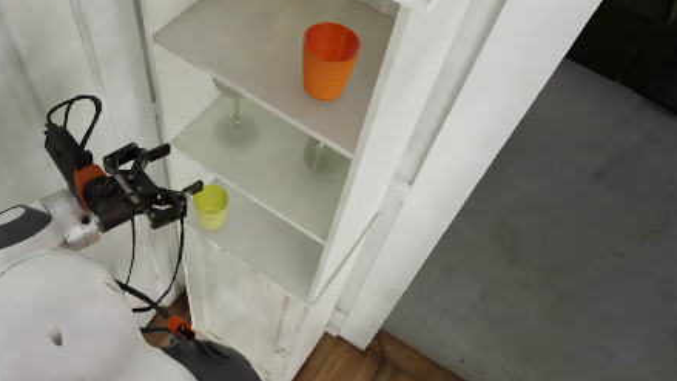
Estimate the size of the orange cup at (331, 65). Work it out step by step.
Actual span ≈ 10.1 cm
Edge pixels: (331, 23), (331, 100)
Apparent span = 100 − 23 = 77 px
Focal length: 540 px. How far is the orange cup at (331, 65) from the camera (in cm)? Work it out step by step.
Depth = focal length × actual span / apparent span = 540 × 10.1 / 77 = 70.8 cm
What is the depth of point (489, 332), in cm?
209.5
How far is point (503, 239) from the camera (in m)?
2.328
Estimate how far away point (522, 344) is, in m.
2.088
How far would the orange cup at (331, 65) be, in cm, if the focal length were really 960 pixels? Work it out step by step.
Depth = focal length × actual span / apparent span = 960 × 10.1 / 77 = 125.9 cm
